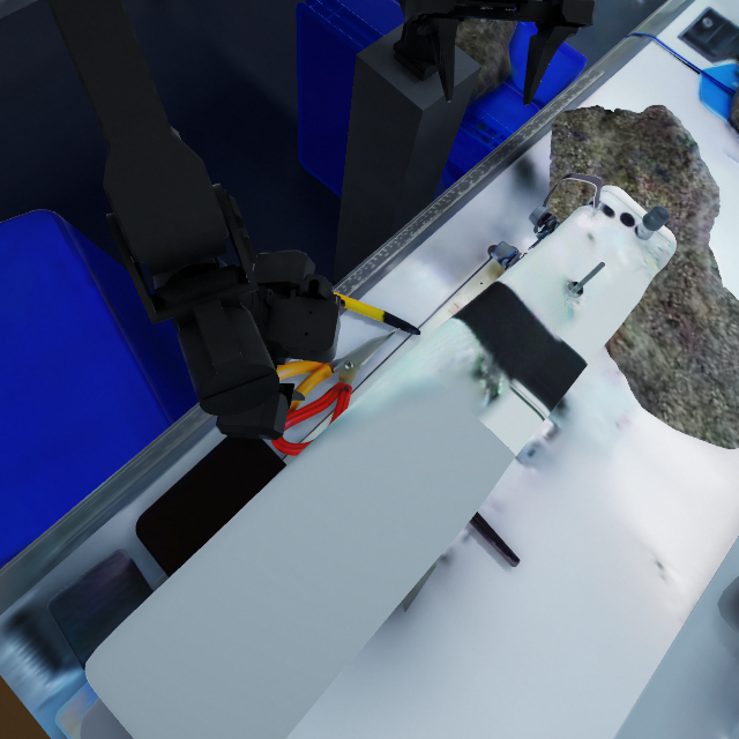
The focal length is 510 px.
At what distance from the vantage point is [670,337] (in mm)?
678

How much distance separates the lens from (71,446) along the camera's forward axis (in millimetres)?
776

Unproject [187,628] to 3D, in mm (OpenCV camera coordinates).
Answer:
(-110, 157, 310)

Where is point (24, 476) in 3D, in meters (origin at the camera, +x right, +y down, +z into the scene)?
(-0.508, 0.157, 0.755)

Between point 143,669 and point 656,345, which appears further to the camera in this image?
point 656,345

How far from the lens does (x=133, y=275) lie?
332 millimetres

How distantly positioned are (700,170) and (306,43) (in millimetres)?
886

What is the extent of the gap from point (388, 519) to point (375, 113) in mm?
717

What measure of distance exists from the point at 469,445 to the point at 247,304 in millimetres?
207

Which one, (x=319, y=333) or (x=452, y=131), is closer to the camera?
(x=319, y=333)

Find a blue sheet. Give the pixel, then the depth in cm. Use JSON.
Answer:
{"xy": [713, 98], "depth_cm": 83.3}

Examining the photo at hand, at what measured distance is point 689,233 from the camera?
73.8 centimetres

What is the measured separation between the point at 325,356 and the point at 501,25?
0.95 metres

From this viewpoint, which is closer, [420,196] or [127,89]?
[127,89]

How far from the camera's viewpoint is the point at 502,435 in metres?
0.37

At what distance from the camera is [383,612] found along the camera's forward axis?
1.075ft

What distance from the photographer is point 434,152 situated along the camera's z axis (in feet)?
3.02

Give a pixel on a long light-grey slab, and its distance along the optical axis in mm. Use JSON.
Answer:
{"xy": [229, 656], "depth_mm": 308}

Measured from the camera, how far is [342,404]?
585 millimetres
